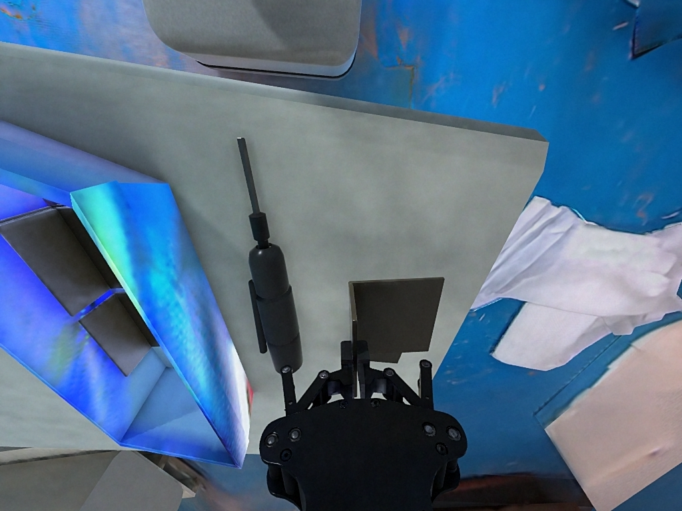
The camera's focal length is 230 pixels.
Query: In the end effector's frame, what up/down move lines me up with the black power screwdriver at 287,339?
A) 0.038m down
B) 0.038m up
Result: A) 0.038m down
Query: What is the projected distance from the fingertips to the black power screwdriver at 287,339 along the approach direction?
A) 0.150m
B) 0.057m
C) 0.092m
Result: B) 0.057m
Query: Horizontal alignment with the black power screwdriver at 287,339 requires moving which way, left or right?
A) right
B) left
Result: B) left
